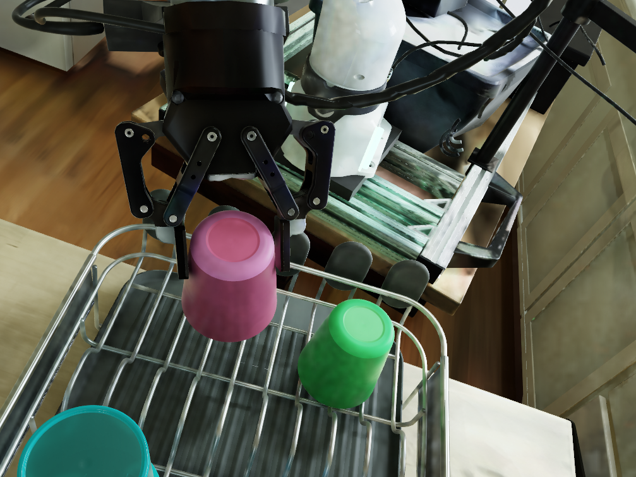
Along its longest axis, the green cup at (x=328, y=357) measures 0.104 m.
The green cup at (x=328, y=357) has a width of 0.067 m.
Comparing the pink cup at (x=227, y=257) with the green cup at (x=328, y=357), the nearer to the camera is the pink cup.
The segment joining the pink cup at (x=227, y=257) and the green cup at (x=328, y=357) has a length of 0.144 m.
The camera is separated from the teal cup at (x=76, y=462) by 0.283 m.
